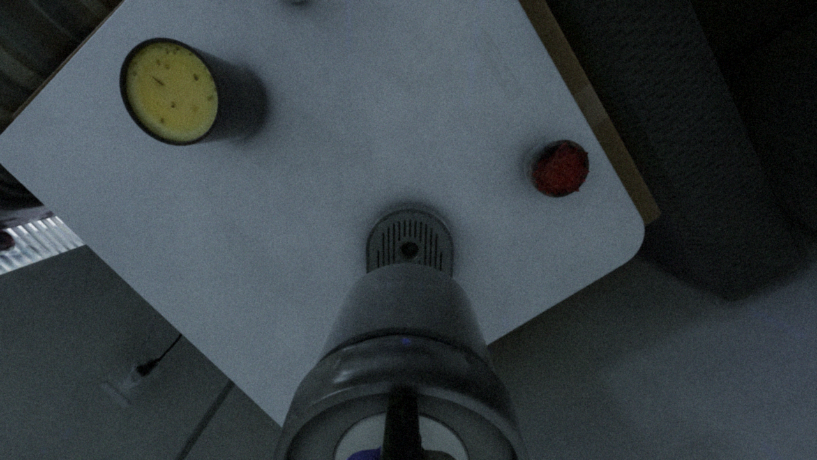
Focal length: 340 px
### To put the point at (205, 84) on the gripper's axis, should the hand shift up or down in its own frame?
up

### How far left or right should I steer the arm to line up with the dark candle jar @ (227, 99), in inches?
left by 6.4 in

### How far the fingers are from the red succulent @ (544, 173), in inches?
11.6 in

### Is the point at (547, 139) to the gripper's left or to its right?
right

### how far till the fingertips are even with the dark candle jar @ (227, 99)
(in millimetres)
199 mm

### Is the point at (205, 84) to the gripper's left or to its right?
left

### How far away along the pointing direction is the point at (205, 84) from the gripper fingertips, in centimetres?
19.2 cm

